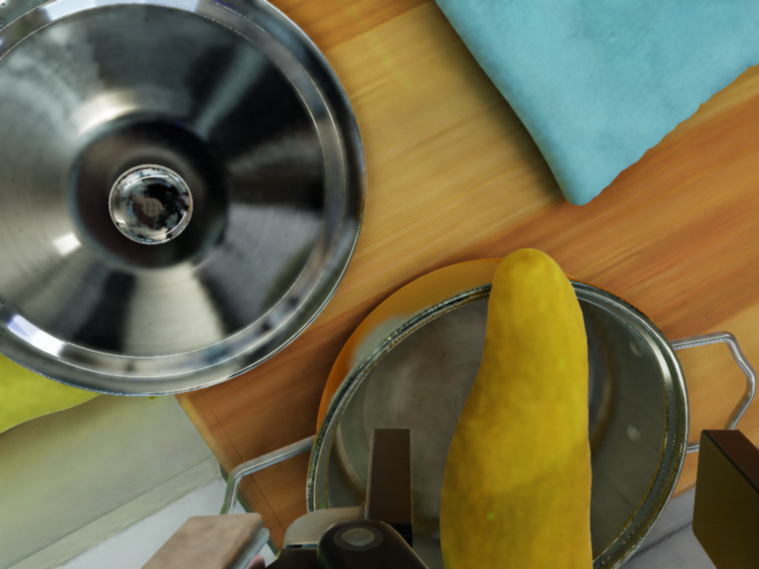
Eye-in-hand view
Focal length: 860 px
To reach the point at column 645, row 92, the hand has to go right.
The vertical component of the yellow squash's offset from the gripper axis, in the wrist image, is 0.4 centimeters up.
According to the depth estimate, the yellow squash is 18.2 centimeters from the camera.
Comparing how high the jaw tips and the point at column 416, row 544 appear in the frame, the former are higher.
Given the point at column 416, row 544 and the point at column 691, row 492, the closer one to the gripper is the point at column 416, row 544.
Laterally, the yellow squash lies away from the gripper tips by 0.2 centimeters left.
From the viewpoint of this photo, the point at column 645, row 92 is 20.3 centimeters away.
